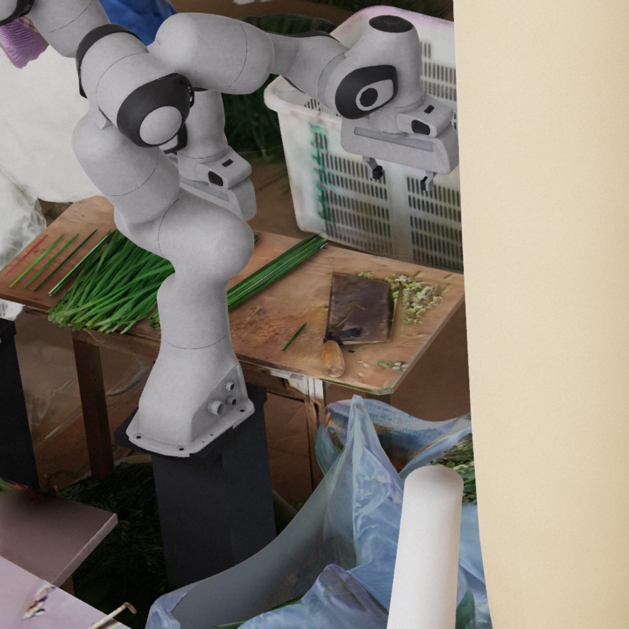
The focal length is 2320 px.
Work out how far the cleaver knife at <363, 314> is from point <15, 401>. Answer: Measured point to point, the cleaver knife at <363, 314> and point <15, 401> are 0.64 metres apart.
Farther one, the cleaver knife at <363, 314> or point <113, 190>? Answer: Ranking the cleaver knife at <363, 314> and point <113, 190> by depth, the farther comes out as the cleaver knife at <363, 314>.
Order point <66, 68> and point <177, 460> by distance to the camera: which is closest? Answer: Weighing point <66, 68> against point <177, 460> for camera distance, the nearer is point <177, 460>.
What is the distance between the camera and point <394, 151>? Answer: From where the picture was taken, point <394, 151> is about 3.71 metres away.
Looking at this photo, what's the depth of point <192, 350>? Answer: In this image, the depth of point <192, 350> is roughly 3.69 metres.
